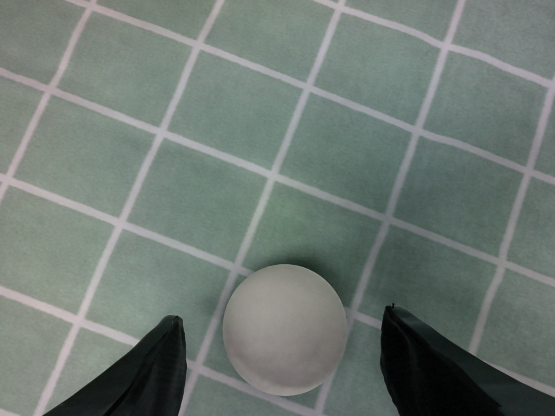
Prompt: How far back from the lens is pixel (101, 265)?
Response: 138 mm

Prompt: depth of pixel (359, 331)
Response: 138 mm

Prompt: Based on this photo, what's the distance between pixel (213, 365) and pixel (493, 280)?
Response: 112 mm

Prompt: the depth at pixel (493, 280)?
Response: 140 mm

